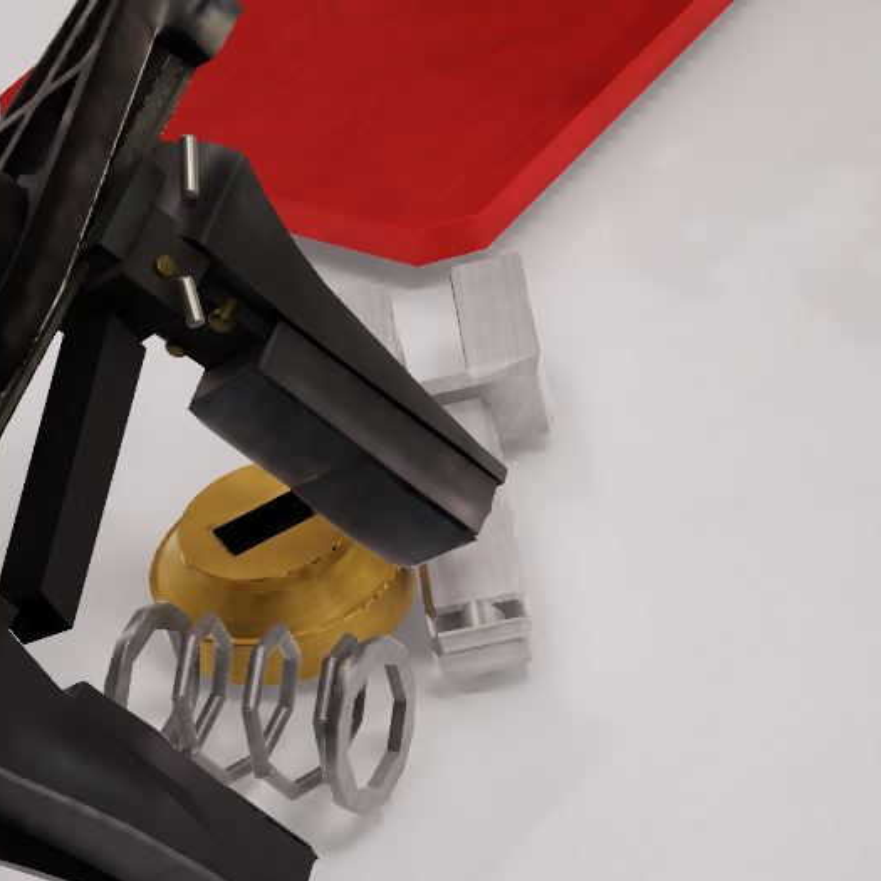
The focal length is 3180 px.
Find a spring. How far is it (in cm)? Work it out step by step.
Location: (329, 714)
Opposite edges: (241, 778), (279, 622)
Size in pixels = sqrt((279 - 241)^2 + (778 - 622)^2) = 161 px
Physical size: about 2.5 cm
Depth = focal length * physical size / size in pixels = 3180 * 2.5 / 161 = 49.4 cm
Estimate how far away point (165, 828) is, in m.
0.43
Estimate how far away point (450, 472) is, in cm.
47.6
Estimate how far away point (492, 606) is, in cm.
49.5
